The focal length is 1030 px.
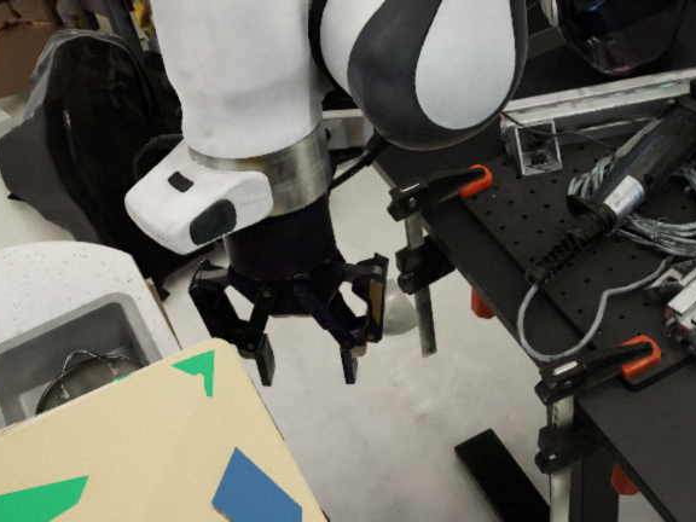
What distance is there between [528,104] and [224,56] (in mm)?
519

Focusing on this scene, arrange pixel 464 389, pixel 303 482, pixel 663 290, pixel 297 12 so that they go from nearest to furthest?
pixel 303 482
pixel 297 12
pixel 663 290
pixel 464 389

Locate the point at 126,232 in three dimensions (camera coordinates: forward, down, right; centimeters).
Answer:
(194.5, -5.3, -41.5)

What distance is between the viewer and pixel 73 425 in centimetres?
31.9

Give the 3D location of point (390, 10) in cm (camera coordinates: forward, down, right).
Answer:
(52.8, -12.9, 2.2)

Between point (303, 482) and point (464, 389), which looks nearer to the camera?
point (303, 482)

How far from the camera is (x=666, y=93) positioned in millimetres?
1003

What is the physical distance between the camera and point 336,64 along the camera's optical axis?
1.910 ft

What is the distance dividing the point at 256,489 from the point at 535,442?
1.380m

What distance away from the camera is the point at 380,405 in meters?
1.734

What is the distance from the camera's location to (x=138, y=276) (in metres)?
1.220

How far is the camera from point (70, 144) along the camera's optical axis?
1.875m

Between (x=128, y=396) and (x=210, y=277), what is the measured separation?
1.289ft

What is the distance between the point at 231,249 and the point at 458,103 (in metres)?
0.208

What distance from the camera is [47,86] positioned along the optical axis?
1878 mm

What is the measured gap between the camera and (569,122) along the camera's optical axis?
1.011 meters

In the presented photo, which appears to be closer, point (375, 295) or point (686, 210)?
point (375, 295)

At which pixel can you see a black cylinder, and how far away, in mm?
(592, 219), 902 mm
